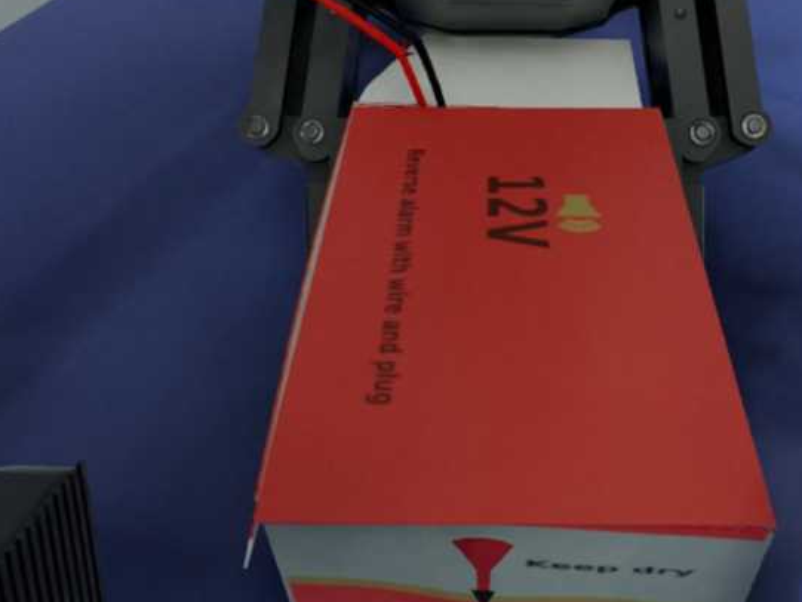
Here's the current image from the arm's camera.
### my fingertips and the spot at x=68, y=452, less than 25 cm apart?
yes

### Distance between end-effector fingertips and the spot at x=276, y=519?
approx 2.1 cm

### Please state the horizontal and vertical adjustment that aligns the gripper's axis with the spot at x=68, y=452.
left 7.2 cm / down 3.4 cm

